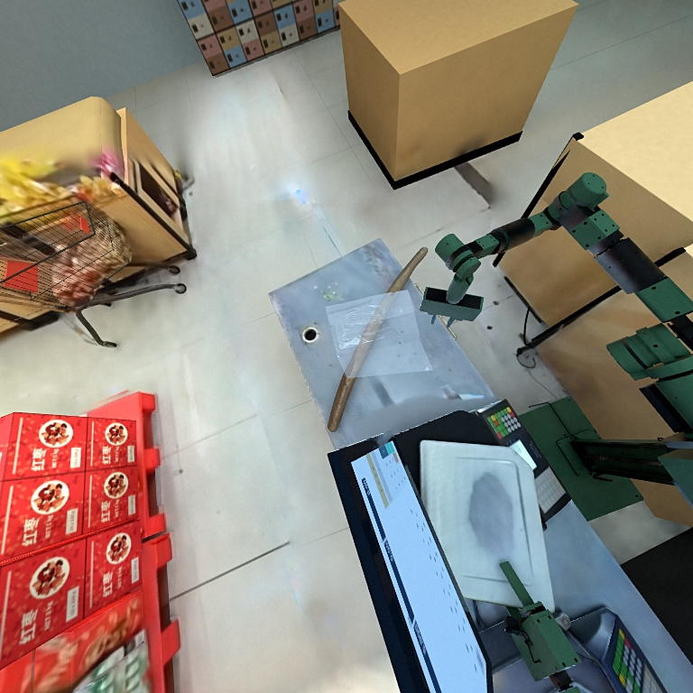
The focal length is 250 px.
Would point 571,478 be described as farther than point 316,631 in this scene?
No

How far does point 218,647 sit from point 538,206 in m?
3.026

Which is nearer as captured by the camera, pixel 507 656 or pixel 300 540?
pixel 507 656

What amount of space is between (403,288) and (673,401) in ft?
2.644

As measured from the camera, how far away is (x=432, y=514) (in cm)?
66.6

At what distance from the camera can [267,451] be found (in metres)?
1.697

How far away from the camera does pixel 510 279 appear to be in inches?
72.74

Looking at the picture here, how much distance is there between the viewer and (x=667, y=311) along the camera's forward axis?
543 mm

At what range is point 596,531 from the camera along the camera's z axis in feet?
4.351

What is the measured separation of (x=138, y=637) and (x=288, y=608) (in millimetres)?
757

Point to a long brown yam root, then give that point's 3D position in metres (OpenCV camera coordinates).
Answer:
(349, 384), at (0.012, 0.142, 0.922)

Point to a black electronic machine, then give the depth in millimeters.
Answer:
(409, 610), 286 millimeters

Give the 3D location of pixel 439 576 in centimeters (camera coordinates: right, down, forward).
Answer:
(14.7, 36.0, 39.1)

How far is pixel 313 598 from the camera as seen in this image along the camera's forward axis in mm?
1391

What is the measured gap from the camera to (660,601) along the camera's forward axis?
102.8 cm

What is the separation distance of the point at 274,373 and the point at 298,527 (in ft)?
3.298

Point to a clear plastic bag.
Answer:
[385,333]

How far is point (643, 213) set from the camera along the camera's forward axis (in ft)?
3.313

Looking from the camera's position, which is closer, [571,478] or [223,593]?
[571,478]

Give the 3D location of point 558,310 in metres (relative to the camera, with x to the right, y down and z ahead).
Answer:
(1.347, -0.227, 1.586)
